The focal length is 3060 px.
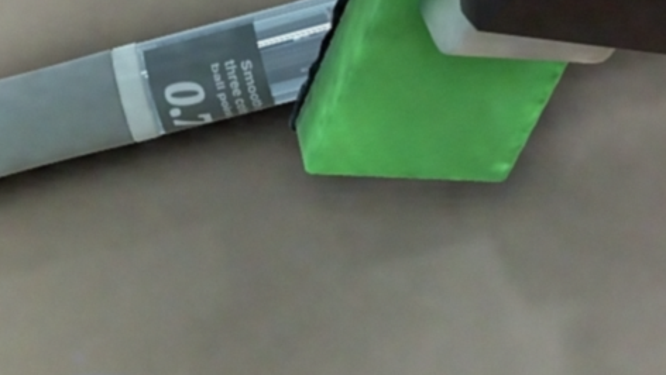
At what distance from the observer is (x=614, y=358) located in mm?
312

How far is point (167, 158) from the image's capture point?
0.340 metres

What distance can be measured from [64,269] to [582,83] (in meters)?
0.060

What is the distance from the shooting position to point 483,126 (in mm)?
312

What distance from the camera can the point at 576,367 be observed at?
31.2 centimetres

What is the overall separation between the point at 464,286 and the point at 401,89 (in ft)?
0.088

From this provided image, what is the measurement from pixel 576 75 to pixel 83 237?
0.057 metres

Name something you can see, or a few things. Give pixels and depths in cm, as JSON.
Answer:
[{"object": "pen", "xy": [222, 75], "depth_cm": 33.3}]

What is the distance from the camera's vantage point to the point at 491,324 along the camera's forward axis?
0.318 meters

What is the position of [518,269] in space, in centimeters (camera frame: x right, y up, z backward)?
(1.9, -0.9, -32.1)

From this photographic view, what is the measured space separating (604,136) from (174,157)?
0.156ft

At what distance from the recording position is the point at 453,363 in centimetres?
31.5

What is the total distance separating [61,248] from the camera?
0.334 metres

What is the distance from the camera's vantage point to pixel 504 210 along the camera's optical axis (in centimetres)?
32.6

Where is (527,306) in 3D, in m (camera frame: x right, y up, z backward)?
(0.020, -0.012, -0.318)
